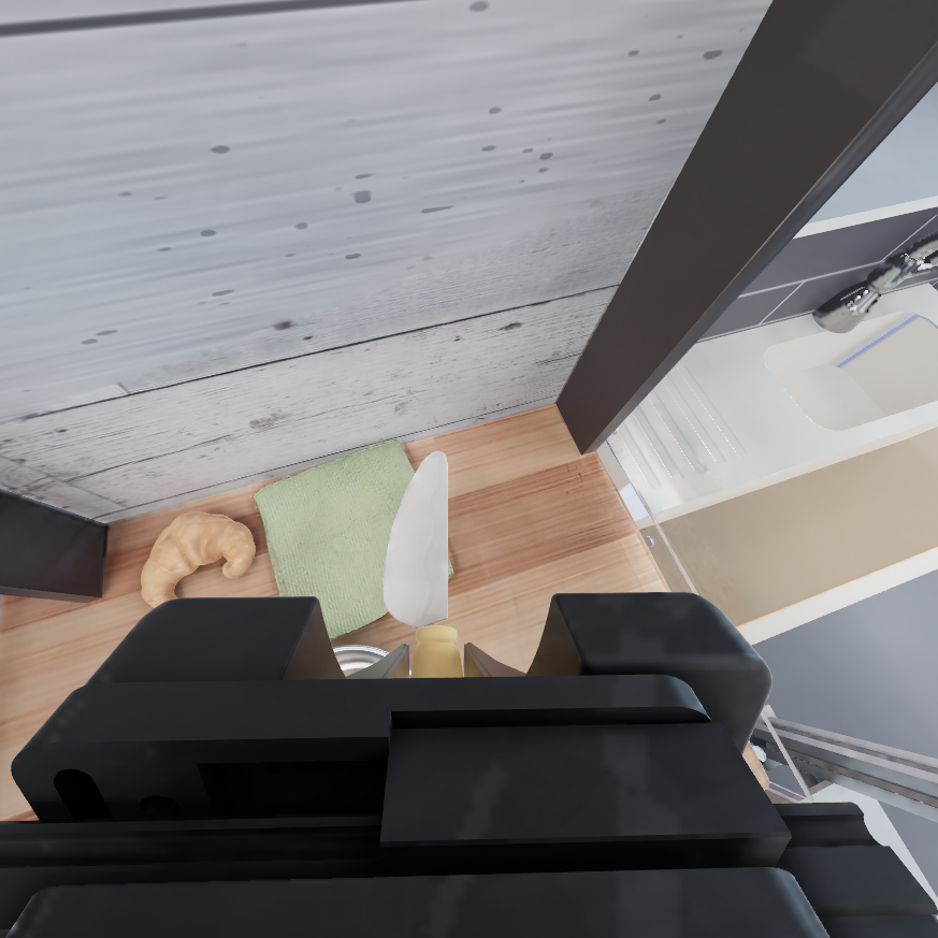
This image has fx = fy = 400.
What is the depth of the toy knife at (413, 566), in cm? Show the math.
Physical size ≈ 2.6 cm
Edge pixels: (384, 568), (447, 564)
Apparent size = √((447 - 384)² + (568 - 564)²) = 63 px
Depth = focal length · physical size / apparent size = 400 · 2.6 / 63 = 16.5 cm
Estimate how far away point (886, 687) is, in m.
0.682
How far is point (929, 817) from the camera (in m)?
0.379
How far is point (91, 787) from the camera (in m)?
0.037
